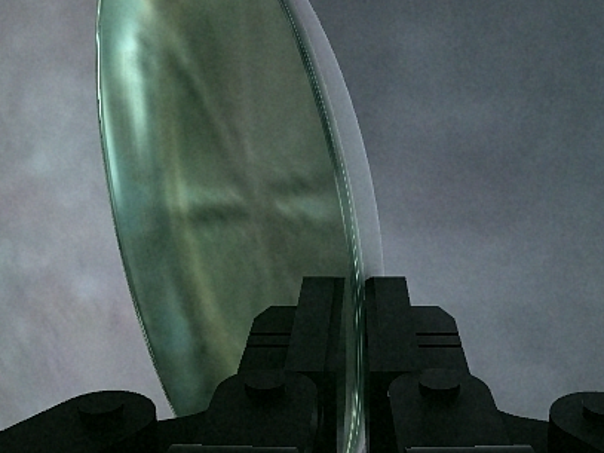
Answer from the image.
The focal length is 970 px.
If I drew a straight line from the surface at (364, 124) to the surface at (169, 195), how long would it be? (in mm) Approximately 56 mm
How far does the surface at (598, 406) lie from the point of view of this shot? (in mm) Approximately 106 mm
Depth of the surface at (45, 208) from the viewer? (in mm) Approximately 367 mm
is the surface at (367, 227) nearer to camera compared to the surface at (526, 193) Yes
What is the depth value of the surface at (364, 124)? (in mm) Approximately 260 mm
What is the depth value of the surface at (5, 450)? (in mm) Approximately 104 mm
